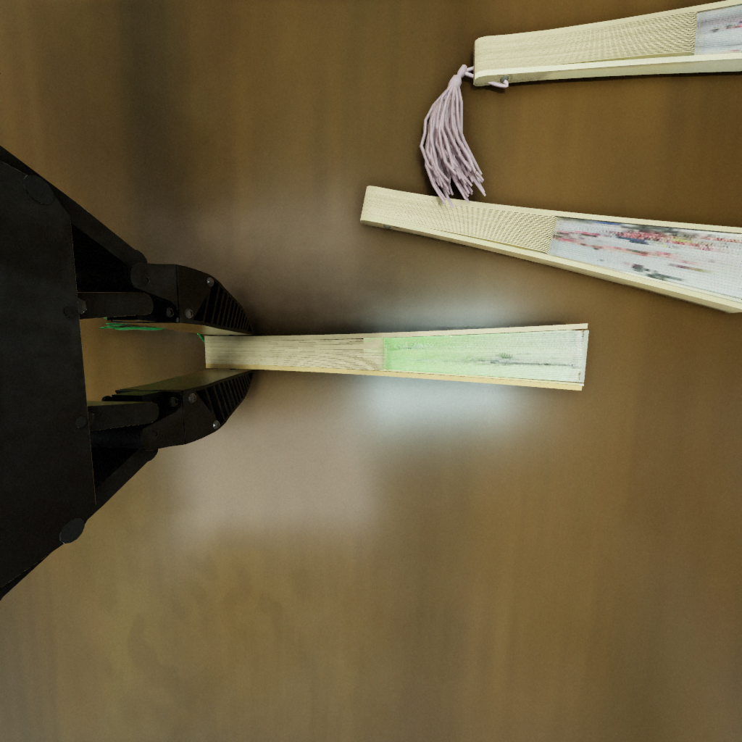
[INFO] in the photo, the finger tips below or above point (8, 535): above
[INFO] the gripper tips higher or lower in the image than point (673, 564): higher
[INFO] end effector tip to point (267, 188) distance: 10.1 cm
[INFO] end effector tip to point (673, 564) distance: 29.5 cm
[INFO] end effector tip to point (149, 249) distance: 9.0 cm
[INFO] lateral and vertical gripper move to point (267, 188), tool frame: right by 1.9 cm, up by 9.9 cm
